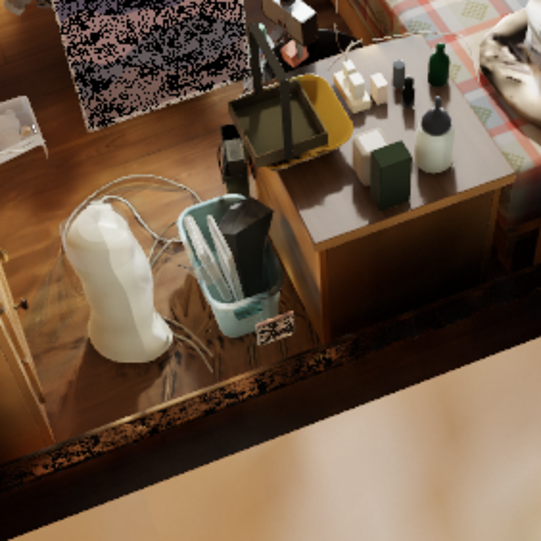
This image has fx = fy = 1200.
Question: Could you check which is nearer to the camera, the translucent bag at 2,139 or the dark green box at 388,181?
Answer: The dark green box.

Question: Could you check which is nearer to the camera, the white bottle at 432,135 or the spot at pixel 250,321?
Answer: The white bottle at 432,135.

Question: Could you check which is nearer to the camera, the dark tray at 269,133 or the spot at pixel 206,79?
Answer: The spot at pixel 206,79.

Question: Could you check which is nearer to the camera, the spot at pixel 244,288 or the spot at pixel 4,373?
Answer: The spot at pixel 4,373.

